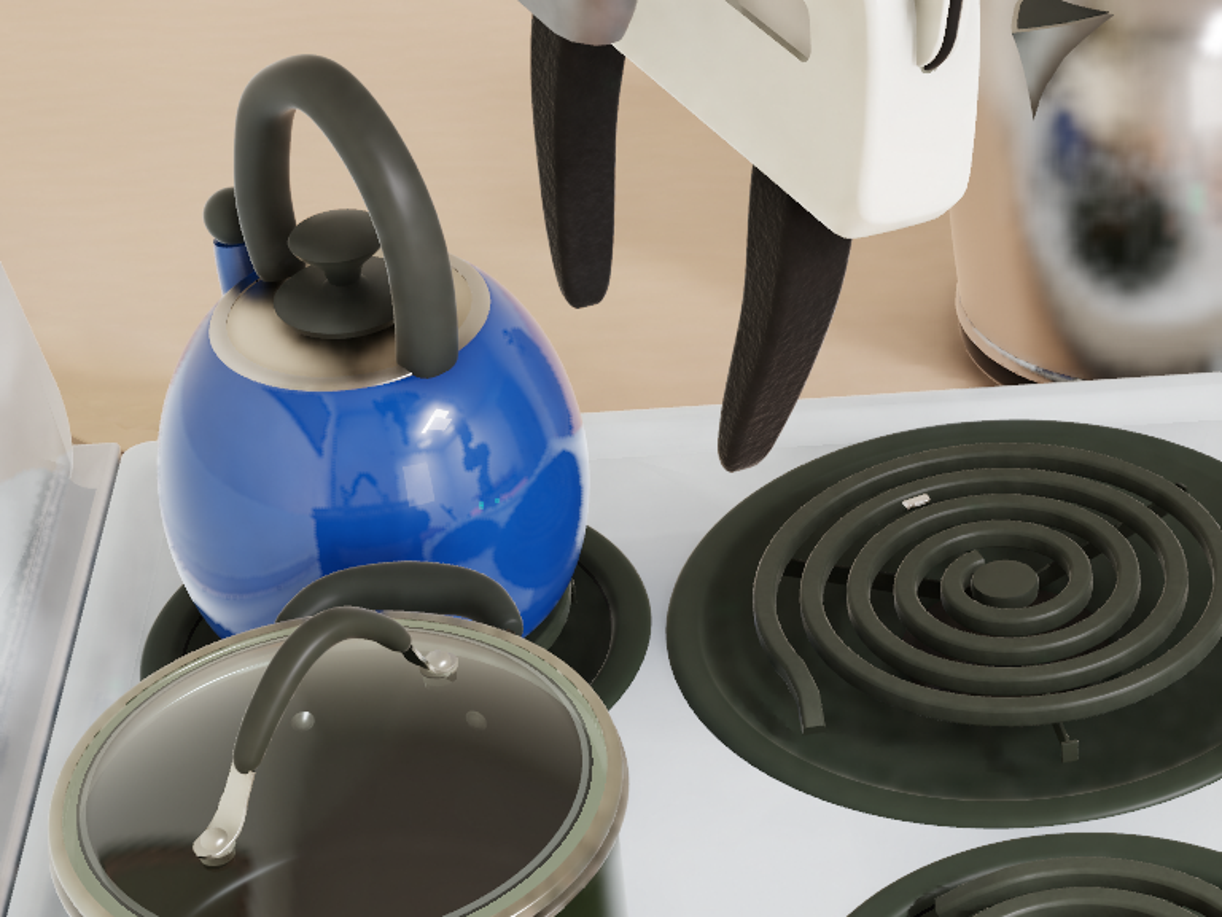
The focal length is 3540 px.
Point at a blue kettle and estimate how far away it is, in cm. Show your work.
Pixel: (374, 357)
Edge pixels: (184, 347), (553, 345)
Apparent size = √((553 − 184)² + (347 − 345)²) = 369 px
Actual size ≈ 13.2 cm
Distance from the camera = focal length × actual size ÷ apparent size = 3540 × 13.2 ÷ 369 = 126.6 cm
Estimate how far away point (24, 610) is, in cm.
135.0
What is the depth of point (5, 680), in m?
1.314
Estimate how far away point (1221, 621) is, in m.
1.273
